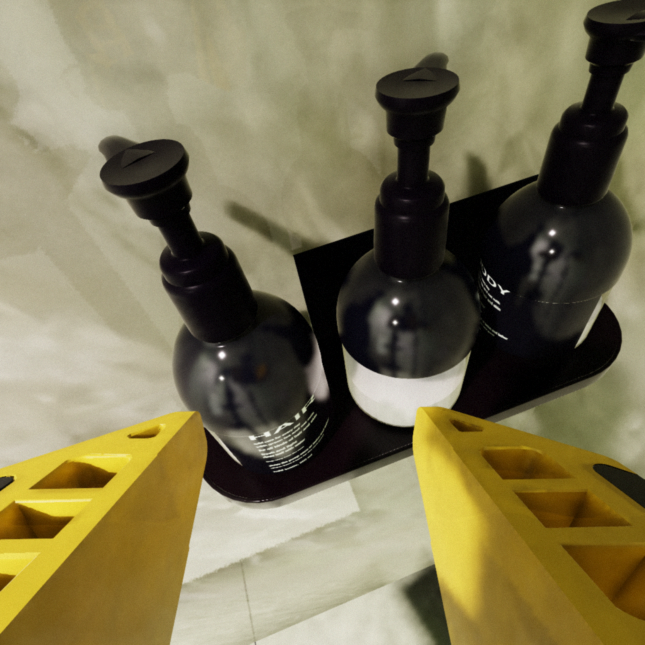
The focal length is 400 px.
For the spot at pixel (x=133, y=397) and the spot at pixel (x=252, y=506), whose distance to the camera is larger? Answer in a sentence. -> That would be the spot at pixel (x=133, y=397).
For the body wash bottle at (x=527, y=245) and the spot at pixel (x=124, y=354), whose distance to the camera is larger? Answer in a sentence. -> That would be the spot at pixel (x=124, y=354).
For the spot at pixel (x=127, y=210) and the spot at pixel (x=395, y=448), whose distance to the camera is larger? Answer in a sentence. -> That would be the spot at pixel (x=395, y=448).
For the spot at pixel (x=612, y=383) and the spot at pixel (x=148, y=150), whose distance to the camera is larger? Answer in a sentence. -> That would be the spot at pixel (x=612, y=383).
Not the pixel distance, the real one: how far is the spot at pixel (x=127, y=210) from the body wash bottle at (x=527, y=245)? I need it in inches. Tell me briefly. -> About 7.1 in apart.
